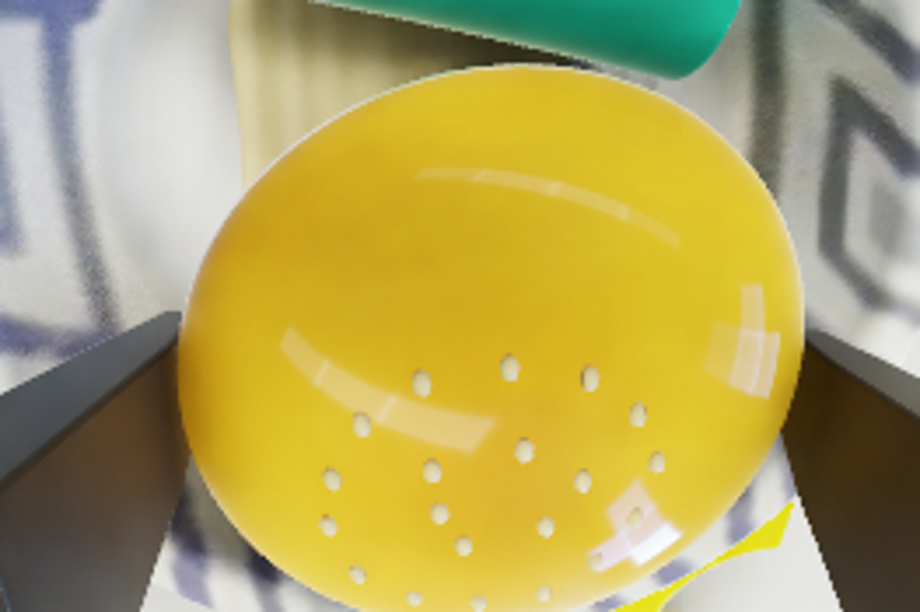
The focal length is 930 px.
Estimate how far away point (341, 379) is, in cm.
8.5
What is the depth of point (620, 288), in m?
0.084
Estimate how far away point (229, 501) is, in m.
0.097
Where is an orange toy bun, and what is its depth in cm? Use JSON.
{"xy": [453, 323], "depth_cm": 8.3}
